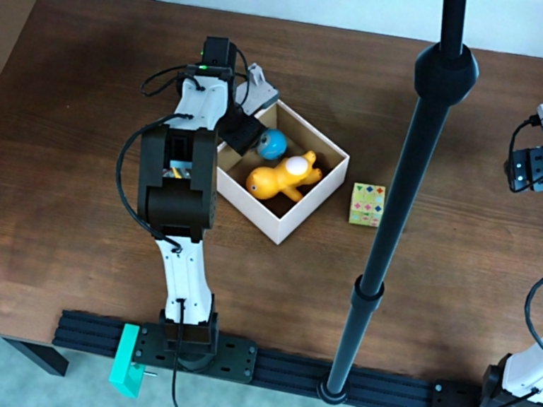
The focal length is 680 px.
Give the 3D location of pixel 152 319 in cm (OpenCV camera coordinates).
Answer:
(-20.8, 20.3, 119.3)

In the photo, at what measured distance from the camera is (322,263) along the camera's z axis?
1.24 m

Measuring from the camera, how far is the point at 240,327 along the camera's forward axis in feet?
3.89

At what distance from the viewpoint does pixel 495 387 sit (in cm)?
100.8

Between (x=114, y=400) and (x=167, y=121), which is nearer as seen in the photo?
(x=167, y=121)

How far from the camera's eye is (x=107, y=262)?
1.24m

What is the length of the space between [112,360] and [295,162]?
0.97 meters

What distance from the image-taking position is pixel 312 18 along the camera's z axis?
1.47 meters

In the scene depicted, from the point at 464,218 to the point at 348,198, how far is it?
0.721ft

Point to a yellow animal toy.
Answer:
(294, 168)

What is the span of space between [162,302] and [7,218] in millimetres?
343

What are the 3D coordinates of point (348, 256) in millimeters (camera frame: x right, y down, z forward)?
(140, 98, 1246)

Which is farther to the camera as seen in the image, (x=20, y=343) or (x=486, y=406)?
(x=20, y=343)

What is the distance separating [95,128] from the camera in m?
1.37

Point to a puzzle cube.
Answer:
(361, 213)

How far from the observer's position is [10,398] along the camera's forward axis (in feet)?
6.10

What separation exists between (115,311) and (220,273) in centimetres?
19.5

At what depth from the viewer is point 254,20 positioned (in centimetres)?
149.3

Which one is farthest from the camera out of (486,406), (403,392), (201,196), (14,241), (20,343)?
(20,343)
